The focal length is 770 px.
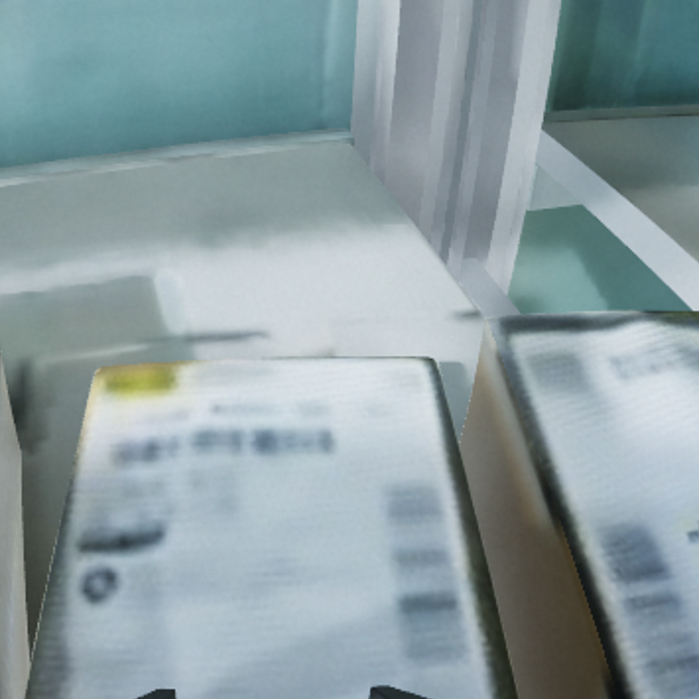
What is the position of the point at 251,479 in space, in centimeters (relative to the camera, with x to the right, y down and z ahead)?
(-1.8, 2.5, 14.3)

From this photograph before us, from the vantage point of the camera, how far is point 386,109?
1.211 feet

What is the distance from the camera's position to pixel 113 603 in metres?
0.120

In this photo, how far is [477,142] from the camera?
41.9cm

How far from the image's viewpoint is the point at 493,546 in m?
0.176

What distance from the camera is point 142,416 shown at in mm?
153

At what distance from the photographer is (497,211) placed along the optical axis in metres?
0.498

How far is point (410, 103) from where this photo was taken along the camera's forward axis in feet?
1.338

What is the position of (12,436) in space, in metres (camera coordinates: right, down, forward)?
(-0.095, 0.027, 0.203)

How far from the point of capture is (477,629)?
0.123m

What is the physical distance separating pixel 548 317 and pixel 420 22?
0.256 meters

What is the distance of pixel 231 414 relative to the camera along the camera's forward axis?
155mm

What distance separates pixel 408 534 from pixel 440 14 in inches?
12.66

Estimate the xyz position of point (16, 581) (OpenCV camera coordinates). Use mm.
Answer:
(-80, 60, 172)

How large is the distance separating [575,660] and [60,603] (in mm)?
90
